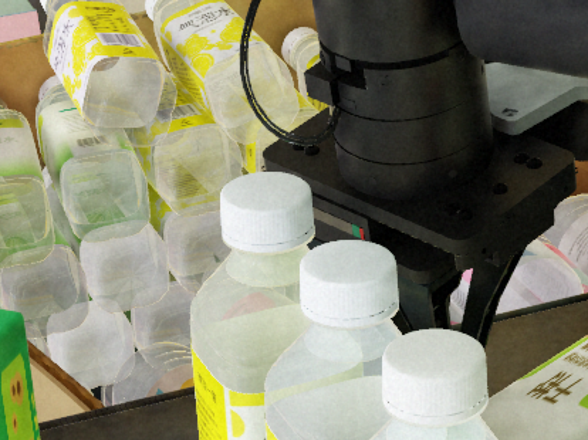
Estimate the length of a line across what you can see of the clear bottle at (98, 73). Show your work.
True span ≈ 6.3 cm
Edges: (68, 92), (148, 43)
Span in pixels = √((148 - 68)² + (92 - 43)²) = 94 px
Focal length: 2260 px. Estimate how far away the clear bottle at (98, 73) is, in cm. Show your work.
Distance = focal length · true span / span in pixels = 2260 · 6.3 / 94 = 151.5 cm
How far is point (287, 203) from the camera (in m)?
0.762
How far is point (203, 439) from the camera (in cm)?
82.0
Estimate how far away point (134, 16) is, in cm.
160.9
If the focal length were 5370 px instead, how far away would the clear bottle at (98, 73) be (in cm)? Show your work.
Distance = focal length · true span / span in pixels = 5370 · 6.3 / 94 = 359.9 cm
